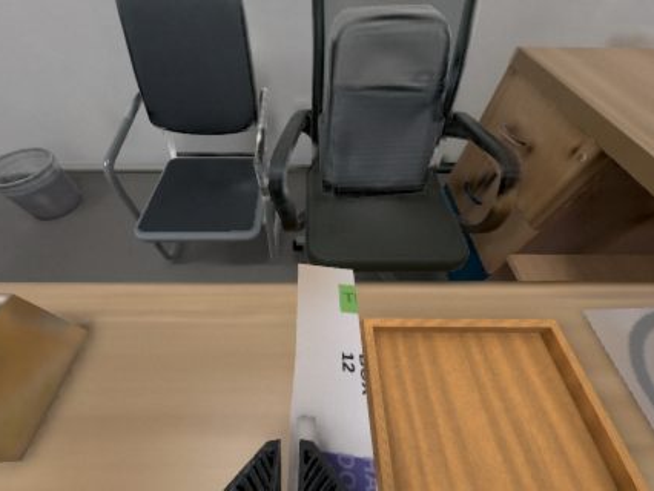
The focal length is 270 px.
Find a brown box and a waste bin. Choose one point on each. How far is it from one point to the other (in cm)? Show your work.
Brown box: at (34, 359), depth ≈ 22.3 cm
Waste bin: at (34, 186), depth ≈ 118.9 cm
Gap across the image ≈ 105.4 cm
Depth gap = 118.9 - 22.3 = 96.6 cm
Total distance = √(gap across the image² + depth gap²) = √(105.4² + 96.6²) = 143.0 cm
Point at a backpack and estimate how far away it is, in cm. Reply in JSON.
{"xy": [399, 54], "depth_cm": 64.2}
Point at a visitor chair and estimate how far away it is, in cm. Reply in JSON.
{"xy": [203, 201], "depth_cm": 97.3}
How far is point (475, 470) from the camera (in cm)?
21.0
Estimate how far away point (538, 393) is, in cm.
24.2
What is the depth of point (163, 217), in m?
0.928
